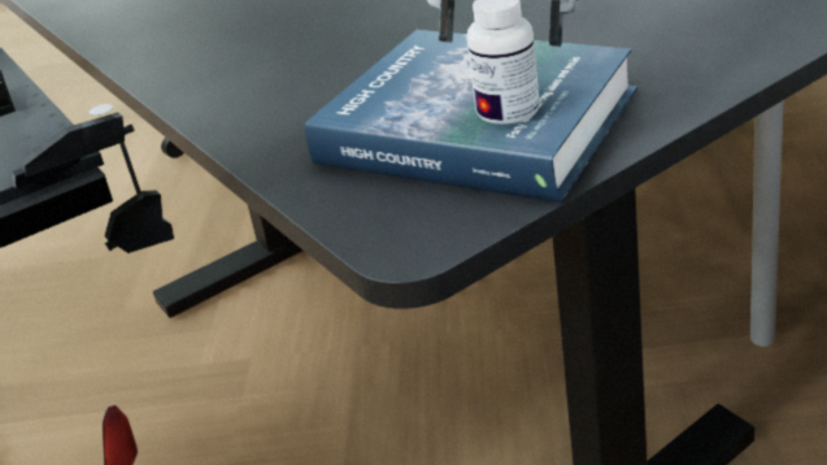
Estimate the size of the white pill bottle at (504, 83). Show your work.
Physical span ~ 8.2 cm
Edge pixels: (499, 28), (509, 123)
Span in the image = sqrt((509 - 499)**2 + (123 - 28)**2) = 96 px
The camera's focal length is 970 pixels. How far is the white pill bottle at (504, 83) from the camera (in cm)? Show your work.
Distance = focal length * physical span / span in the image = 970 * 8.2 / 96 = 82.9 cm
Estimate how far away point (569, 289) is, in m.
1.110
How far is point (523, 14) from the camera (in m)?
1.151
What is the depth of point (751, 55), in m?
0.994
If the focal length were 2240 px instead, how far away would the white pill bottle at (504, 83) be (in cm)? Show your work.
Distance = focal length * physical span / span in the image = 2240 * 8.2 / 96 = 191.3 cm
